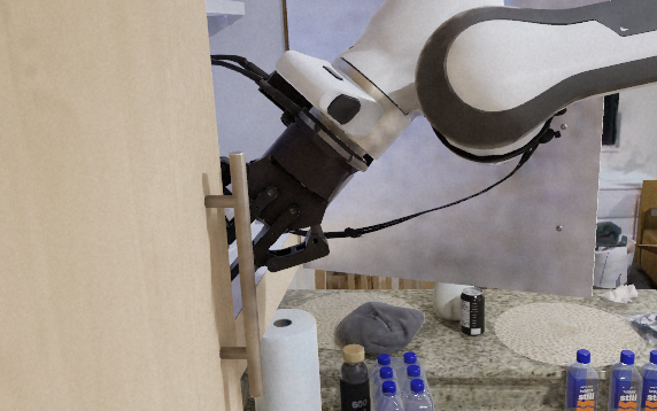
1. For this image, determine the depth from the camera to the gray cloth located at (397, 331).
about 166.9 centimetres
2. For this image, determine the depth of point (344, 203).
about 91.9 centimetres
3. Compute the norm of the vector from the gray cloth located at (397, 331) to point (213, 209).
about 122.2 centimetres
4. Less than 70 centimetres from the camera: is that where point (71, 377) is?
yes
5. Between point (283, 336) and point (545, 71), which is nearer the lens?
point (545, 71)
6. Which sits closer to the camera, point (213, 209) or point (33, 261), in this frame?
point (33, 261)
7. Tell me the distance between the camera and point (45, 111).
about 29.3 centimetres
